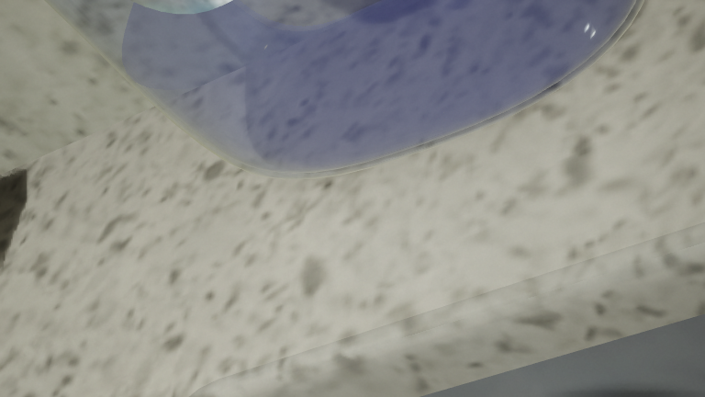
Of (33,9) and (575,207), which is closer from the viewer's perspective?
(575,207)

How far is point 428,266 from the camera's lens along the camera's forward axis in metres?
0.32

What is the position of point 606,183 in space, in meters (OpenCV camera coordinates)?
(0.053, -0.003, 0.302)

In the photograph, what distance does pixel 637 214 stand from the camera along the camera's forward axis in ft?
0.96

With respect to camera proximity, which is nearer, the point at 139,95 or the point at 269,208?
the point at 269,208

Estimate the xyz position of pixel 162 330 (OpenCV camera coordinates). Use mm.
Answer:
(-47, 33, 362)

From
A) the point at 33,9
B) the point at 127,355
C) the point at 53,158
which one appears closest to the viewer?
the point at 127,355

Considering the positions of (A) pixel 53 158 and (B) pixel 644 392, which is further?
(A) pixel 53 158

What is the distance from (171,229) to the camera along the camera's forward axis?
0.39 metres

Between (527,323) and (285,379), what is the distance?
0.06 metres

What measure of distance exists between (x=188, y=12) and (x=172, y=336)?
9.2cm

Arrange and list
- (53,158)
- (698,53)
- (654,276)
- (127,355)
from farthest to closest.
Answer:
(53,158) → (127,355) → (698,53) → (654,276)

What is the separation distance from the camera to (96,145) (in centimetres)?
43.4

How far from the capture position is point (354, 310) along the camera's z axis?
32.4 centimetres

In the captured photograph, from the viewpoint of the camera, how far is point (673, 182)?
291 mm

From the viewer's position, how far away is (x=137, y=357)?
36.2 centimetres

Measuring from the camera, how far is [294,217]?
0.36 metres

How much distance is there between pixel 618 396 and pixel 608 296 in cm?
4.2

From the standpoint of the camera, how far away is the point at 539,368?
1.051 ft

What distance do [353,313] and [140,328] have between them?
7.0cm

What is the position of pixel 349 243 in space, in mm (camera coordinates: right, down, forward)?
(-1, 11, 339)

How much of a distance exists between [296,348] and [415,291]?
32 millimetres

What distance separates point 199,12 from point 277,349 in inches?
3.18
